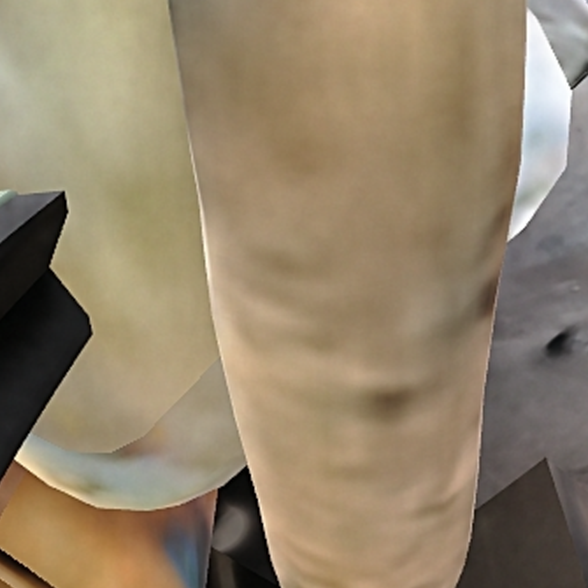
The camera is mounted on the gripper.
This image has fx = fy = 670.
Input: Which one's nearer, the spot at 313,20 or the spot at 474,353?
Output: spot at 313,20
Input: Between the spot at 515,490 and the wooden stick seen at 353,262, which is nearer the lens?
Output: wooden stick seen at 353,262
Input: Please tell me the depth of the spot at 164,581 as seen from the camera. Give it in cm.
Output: 27.1
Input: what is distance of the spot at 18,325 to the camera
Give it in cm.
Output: 7.9
